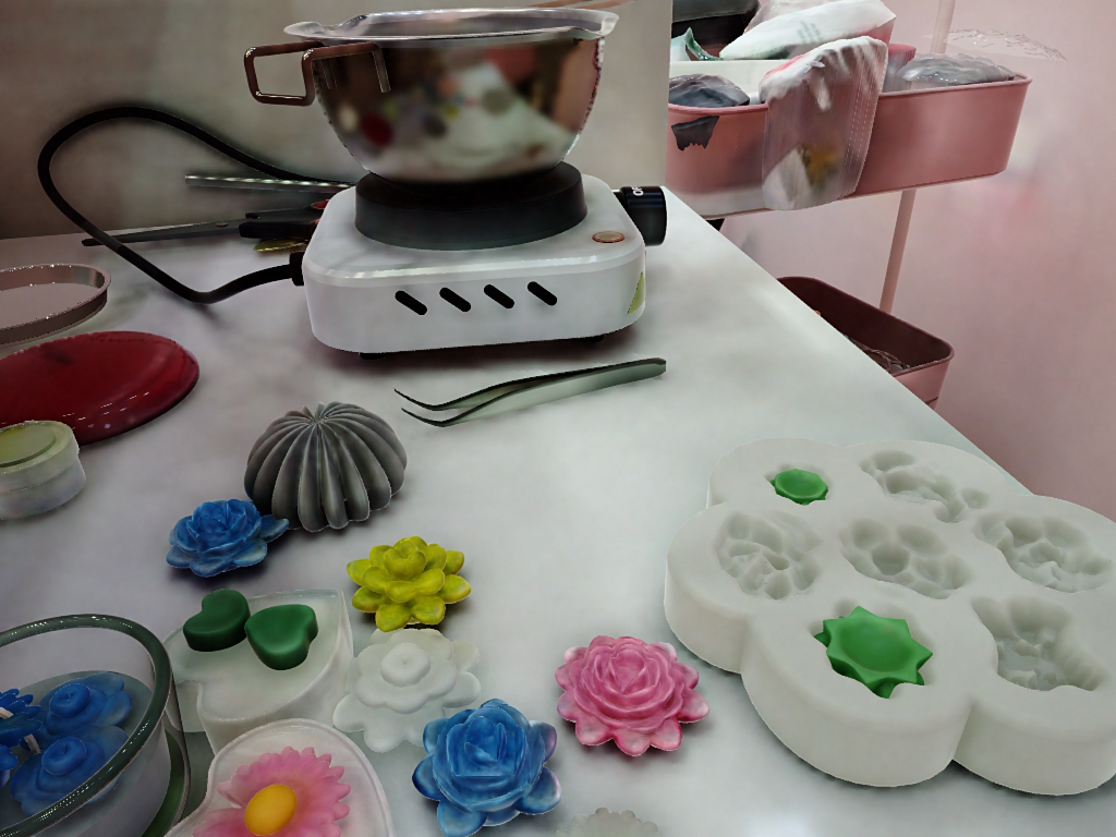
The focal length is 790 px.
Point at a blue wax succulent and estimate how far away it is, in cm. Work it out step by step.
Pixel: (486, 762)
Edges: (415, 787), (556, 744)
Apparent size = sqrt((556 - 415)^2 + (787 - 744)^2) = 147 px
True size: about 3.2 cm
Distance = focal length * true size / apparent size = 790 * 3.2 / 147 = 17.2 cm
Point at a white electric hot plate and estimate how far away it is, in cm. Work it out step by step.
Pixel: (577, 266)
Edges: (290, 271), (644, 249)
Apparent size = sqrt((644 - 290)^2 + (271 - 249)^2) = 355 px
True size: about 16.0 cm
Distance = focal length * true size / apparent size = 790 * 16.0 / 355 = 35.6 cm
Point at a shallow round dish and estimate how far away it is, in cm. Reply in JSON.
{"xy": [59, 289], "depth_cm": 45.1}
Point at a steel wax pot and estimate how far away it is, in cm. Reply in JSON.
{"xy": [535, 64], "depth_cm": 30.1}
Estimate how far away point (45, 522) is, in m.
0.270
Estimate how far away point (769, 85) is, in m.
0.645
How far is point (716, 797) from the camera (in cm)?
17.7
